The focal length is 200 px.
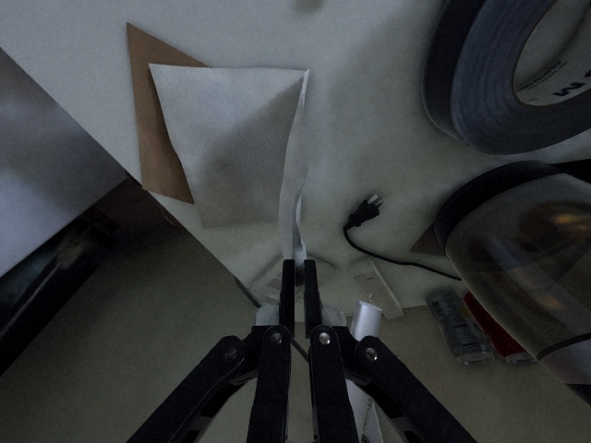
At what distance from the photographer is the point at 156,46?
0.534 feet

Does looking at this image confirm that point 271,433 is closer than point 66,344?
Yes

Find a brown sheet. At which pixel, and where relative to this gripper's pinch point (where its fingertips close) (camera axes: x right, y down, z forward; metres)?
(159,165), offset (-0.163, -0.095, 0.108)

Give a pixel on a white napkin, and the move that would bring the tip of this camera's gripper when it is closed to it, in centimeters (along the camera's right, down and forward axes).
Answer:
[250,128], offset (-4.6, -12.1, 6.9)

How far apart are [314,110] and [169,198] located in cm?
21.8

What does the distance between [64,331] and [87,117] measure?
4.252 feet

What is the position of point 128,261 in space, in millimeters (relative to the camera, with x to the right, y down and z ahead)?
(-1005, 242, 1191)

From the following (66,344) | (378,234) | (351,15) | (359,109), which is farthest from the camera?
(66,344)

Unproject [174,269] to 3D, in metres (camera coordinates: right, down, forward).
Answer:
(-0.589, 0.232, 0.964)

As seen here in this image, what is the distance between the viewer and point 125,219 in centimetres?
129.4

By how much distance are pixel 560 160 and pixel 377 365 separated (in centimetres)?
34.0

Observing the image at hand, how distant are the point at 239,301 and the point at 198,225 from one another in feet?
1.559

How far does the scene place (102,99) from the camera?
19.0 centimetres

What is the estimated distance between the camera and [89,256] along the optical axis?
4.134 feet

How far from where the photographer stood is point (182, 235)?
3.867 feet

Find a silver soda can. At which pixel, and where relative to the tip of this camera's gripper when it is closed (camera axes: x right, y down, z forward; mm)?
(470,342), offset (300, 180, 216)

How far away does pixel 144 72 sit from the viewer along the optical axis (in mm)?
174

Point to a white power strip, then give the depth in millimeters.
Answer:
(383, 300), 392 millimeters

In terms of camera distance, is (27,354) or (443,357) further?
(27,354)

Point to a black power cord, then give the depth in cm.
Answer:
(369,208), 25.4 cm

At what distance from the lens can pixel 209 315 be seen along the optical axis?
693 mm

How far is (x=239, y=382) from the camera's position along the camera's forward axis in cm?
8.5
